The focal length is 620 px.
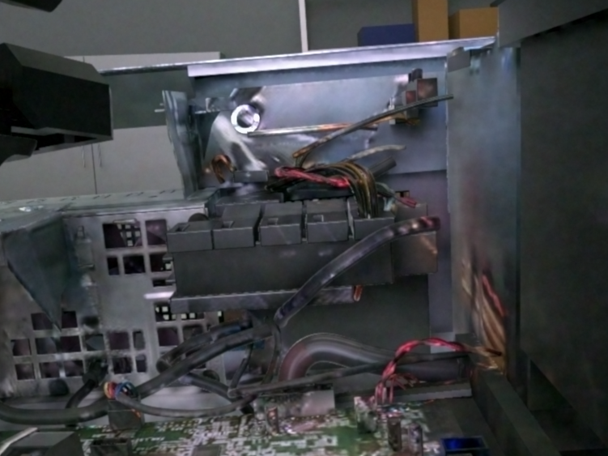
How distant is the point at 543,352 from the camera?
0.171 m

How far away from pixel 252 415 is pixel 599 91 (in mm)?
184

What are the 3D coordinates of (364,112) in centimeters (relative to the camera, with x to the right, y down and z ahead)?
(3.3, -6.3, 34.0)

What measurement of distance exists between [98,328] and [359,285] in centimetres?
14.0

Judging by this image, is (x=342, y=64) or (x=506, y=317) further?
(x=342, y=64)

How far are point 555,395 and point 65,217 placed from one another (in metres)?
0.245

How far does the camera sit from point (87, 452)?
0.779ft

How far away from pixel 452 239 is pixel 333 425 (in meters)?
0.122

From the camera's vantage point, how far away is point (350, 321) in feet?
1.068

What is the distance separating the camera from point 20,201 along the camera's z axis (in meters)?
0.364

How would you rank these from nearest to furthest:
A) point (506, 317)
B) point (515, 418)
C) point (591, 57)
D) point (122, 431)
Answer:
point (591, 57), point (515, 418), point (506, 317), point (122, 431)

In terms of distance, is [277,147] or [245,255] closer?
[245,255]

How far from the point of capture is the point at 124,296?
315 mm

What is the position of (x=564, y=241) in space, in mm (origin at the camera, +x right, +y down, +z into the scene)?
(63, 3, 152)

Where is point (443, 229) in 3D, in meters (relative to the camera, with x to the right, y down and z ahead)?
(0.080, 0.001, 0.359)

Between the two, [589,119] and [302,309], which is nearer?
[589,119]

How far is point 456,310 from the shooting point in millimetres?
319

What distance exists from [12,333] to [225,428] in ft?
0.464

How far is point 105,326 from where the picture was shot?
318 mm

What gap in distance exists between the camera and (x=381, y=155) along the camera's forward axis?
0.344m

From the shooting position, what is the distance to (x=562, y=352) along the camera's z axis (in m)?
0.158

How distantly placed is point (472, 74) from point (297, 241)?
0.329ft

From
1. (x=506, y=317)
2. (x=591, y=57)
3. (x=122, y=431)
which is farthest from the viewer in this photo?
(x=122, y=431)
